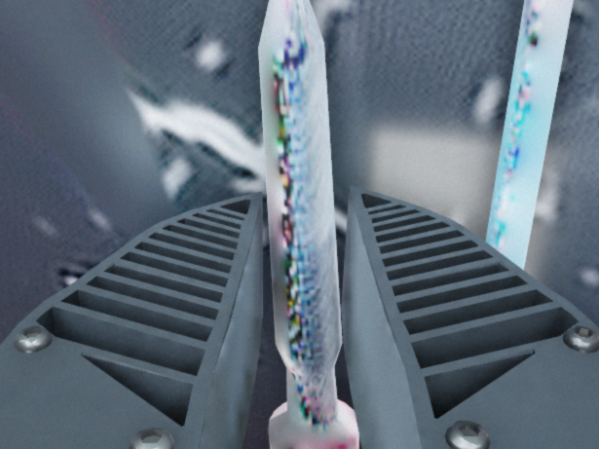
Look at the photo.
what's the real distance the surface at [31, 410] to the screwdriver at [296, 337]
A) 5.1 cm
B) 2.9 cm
A)

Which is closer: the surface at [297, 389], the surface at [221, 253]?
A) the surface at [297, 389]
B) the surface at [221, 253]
B)

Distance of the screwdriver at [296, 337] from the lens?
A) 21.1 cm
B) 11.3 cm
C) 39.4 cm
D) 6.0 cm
B)

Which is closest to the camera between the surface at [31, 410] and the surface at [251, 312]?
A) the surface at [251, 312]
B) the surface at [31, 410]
B)

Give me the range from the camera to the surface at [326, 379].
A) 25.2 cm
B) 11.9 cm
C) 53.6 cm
B)

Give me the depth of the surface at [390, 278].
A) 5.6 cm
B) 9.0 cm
B)

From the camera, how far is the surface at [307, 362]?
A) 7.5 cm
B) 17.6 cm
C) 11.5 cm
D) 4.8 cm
C)

